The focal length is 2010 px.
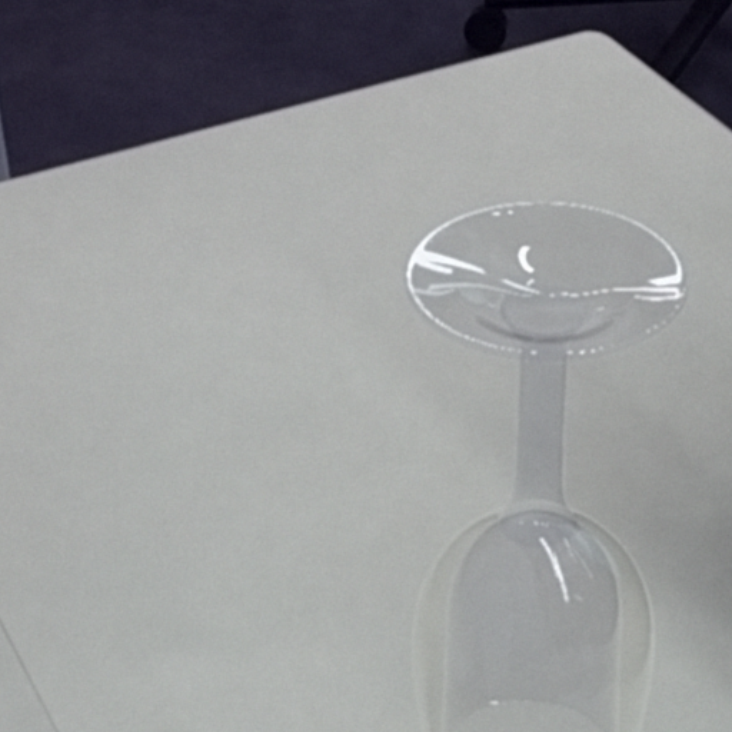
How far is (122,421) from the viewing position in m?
0.746

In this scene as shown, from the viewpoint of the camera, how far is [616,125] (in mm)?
919

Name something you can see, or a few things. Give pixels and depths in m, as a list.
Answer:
- wine glass [496, 615]: 0.534 m

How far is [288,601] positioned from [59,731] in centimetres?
9.0

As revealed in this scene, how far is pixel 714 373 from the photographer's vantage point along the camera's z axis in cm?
76.0

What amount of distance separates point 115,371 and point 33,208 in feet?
0.426

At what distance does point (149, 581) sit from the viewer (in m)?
0.672

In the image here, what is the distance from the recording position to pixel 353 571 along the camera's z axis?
67.4 centimetres

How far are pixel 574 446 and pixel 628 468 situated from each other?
2.3cm

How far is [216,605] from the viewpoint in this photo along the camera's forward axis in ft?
2.170

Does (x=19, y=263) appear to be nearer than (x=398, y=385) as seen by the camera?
No

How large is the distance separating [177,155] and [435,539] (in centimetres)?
28.9

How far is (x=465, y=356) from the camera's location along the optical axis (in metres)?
0.774

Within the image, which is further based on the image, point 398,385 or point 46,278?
point 46,278

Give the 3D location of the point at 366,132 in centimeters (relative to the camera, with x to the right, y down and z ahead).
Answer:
(0.1, -10.5, 91.9)

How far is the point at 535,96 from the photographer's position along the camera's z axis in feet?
3.094

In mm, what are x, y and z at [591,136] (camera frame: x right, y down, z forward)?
(102, -103, 911)
